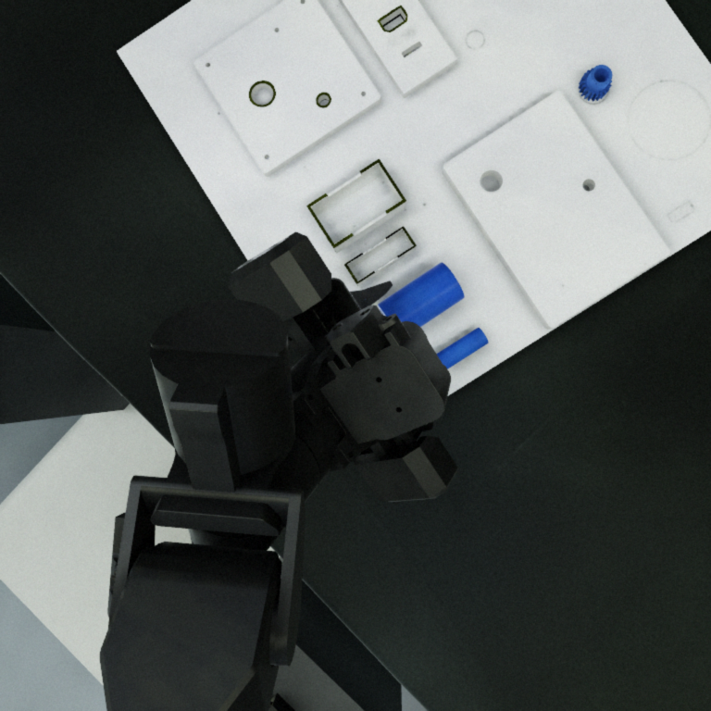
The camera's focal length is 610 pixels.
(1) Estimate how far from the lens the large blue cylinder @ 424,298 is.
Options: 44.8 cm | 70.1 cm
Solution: 44.8 cm
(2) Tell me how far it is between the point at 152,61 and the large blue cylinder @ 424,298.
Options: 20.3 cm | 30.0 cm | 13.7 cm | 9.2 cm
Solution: 30.0 cm
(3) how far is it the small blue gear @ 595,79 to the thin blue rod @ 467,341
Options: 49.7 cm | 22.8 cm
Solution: 22.8 cm
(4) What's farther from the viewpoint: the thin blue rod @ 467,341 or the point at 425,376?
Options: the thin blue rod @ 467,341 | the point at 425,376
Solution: the thin blue rod @ 467,341
